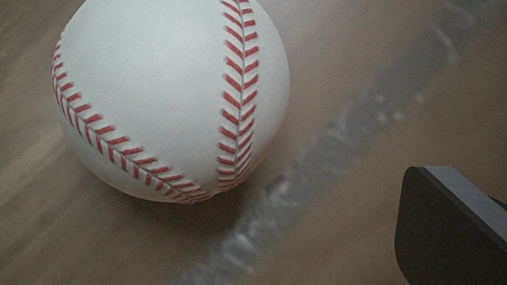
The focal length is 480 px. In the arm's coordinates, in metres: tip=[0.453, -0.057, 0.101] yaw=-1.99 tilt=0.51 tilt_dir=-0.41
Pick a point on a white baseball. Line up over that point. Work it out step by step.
White baseball: at (184, 64)
Spot straight below the gripper: (186, 199)
Offset right in the picture ≈ 0.000 m
Offset up in the picture ≈ 0.032 m
Picture right, in the arm's axes = (cos(yaw), sin(yaw)) = (cos(-1.99), sin(-1.99)) = (-0.407, -0.913)
Picture up, in the arm's axes = (-sin(yaw), cos(yaw)) = (0.913, -0.407)
Move = offset right × picture right + offset up × picture up = 0.000 × (-0.407, -0.913) + 0.032 × (0.913, -0.407) = (0.029, -0.013) m
New position = tip + move = (0.453, -0.057) + (0.029, -0.013) = (0.482, -0.070) m
Distance to move = √(0.029² + (-0.013)²) = 0.032 m
Already lined up (within 0.02 m)? 0.032 ≥ 0.02, so no
